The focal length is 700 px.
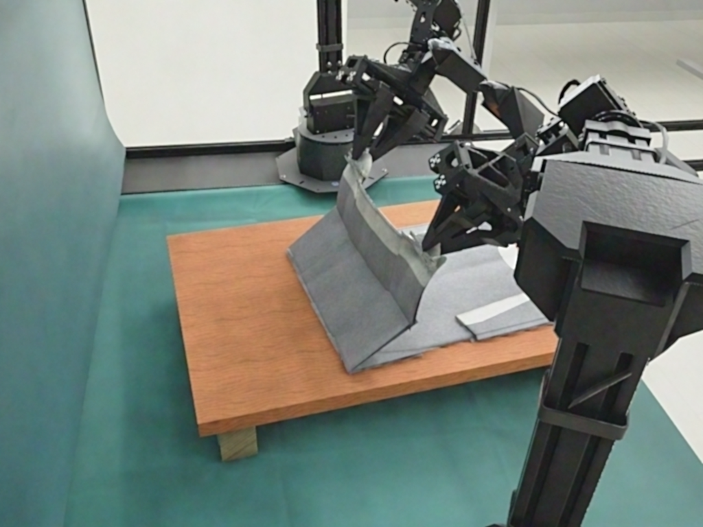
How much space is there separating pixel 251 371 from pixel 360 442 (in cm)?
15.4

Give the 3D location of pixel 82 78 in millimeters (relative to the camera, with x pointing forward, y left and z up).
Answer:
(1151, 443, 305)

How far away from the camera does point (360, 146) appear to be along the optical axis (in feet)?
2.85

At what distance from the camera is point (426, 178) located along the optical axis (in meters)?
1.31

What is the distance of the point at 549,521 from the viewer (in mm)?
424

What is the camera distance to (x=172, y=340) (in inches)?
37.31

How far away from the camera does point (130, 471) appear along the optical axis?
0.77 meters

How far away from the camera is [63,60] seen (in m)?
1.02

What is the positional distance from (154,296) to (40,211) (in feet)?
0.78

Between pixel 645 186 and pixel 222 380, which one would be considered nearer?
pixel 645 186

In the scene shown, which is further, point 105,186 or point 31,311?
point 105,186

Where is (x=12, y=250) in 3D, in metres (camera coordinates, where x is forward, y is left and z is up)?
(0.710, 0.345, 0.013)

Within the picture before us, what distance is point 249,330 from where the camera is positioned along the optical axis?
0.83 metres

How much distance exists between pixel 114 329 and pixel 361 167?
41.0 centimetres

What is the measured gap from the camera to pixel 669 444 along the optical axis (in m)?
0.82

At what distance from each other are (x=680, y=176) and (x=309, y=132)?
94.4 centimetres

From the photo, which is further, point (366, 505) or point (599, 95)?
point (366, 505)

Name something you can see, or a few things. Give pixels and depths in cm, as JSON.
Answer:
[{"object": "wooden platform", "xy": [250, 315], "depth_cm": 85.3}]
